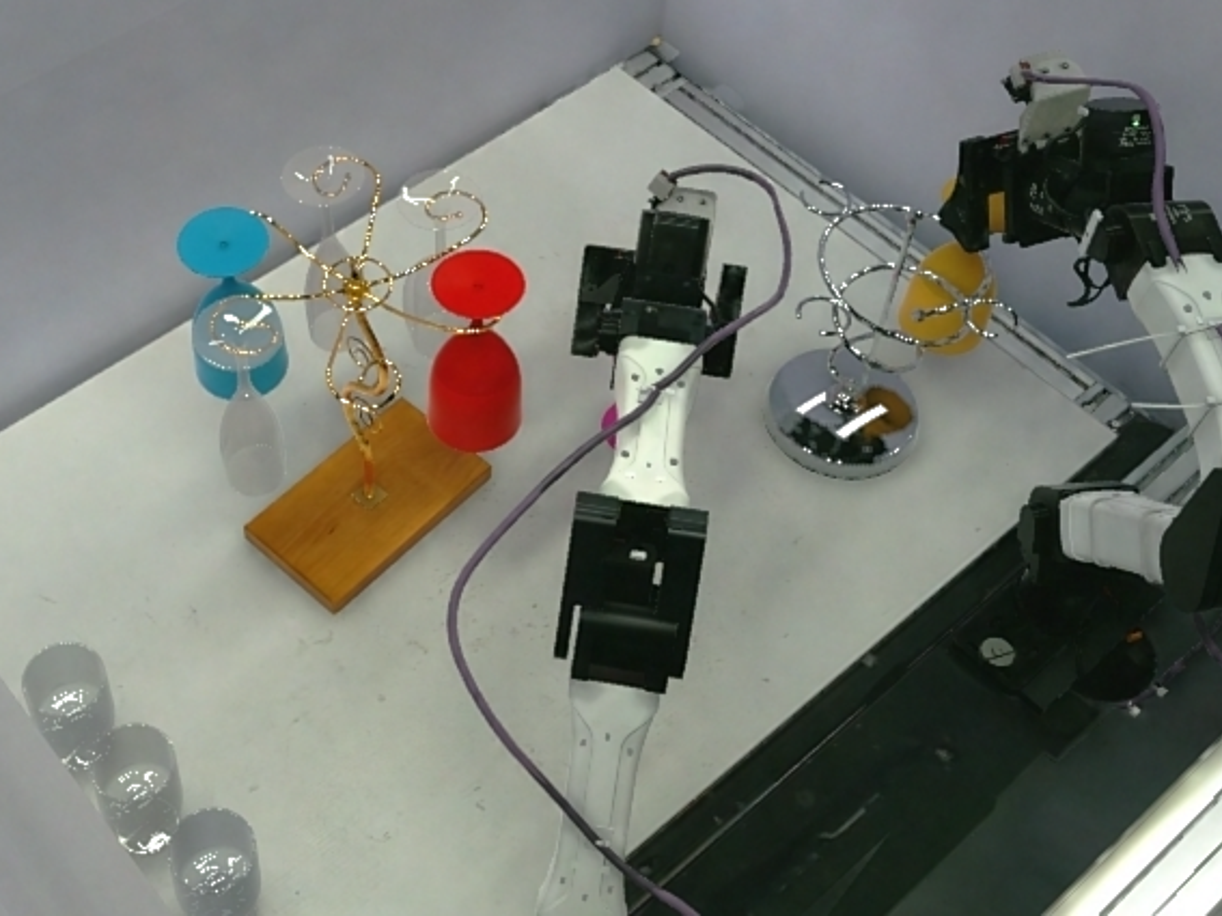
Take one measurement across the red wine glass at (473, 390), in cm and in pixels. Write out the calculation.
Real size: about 7.6 cm
Edges: (429, 390), (521, 390)
Size in the image = 521 - 429 = 92 px
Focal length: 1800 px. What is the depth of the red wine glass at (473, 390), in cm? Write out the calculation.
Distance from the camera = focal length * real size / size in the image = 1800 * 7.6 / 92 = 148.7 cm
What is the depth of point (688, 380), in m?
1.335
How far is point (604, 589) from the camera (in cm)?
122.1
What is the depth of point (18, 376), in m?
1.743
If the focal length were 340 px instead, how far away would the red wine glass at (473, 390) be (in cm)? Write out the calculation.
Distance from the camera = focal length * real size / size in the image = 340 * 7.6 / 92 = 28.1 cm
